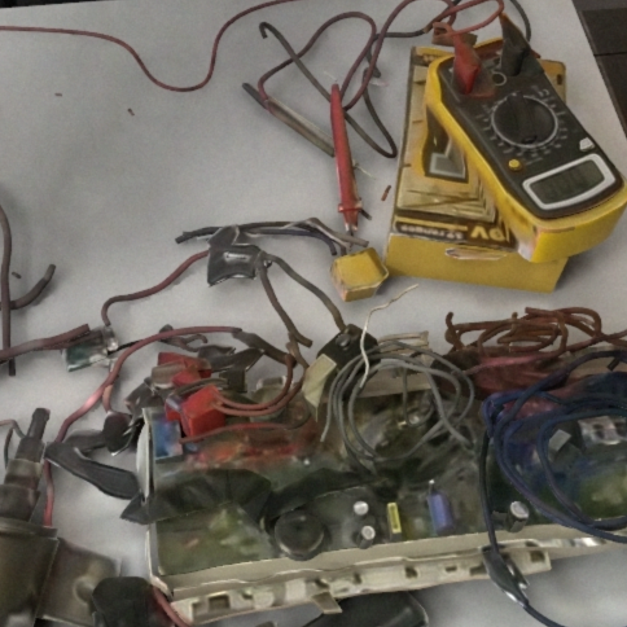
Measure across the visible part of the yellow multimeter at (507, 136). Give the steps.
True size ≈ 7.7 cm
Opposite edges: (459, 170), (562, 99)
Apparent size = √((562 - 459)² + (170 - 99)²) = 125 px
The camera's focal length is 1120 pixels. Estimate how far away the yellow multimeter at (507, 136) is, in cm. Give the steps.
Depth = focal length · true size / apparent size = 1120 · 7.7 / 125 = 69.0 cm
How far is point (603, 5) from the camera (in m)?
1.995
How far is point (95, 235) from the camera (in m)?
0.710
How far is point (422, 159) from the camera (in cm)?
70.6
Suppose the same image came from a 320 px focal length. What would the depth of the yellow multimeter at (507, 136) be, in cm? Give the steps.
Depth = focal length · true size / apparent size = 320 · 7.7 / 125 = 19.7 cm
